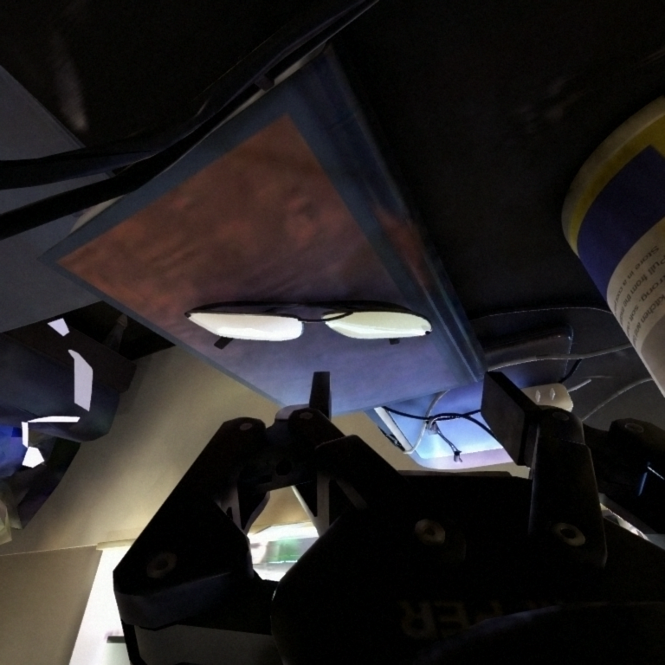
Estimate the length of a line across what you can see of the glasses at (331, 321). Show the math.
True span ≈ 12.3 cm
Edge pixels: (199, 326), (429, 319)
Span in the image = √((429 − 199)² + (326 − 319)²) = 230 px
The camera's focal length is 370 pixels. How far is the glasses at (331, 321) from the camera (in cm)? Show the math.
Distance from the camera = focal length × true span ÷ span in the image = 370 × 12.3 ÷ 230 = 19.8 cm
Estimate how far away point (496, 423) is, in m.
0.147
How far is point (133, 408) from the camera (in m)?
1.315
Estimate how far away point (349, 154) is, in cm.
13.8
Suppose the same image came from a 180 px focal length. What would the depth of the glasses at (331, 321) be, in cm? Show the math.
Distance from the camera = focal length × true span ÷ span in the image = 180 × 12.3 ÷ 230 = 9.6 cm
